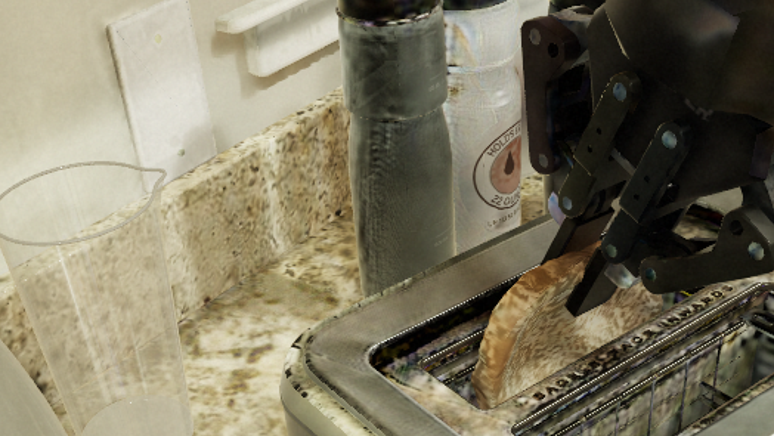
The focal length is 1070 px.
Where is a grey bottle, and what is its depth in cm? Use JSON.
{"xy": [417, 229], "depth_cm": 74.3}
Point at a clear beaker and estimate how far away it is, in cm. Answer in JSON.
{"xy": [117, 315], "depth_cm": 60.7}
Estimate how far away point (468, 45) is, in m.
0.730
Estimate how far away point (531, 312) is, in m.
0.413
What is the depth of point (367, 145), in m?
0.717
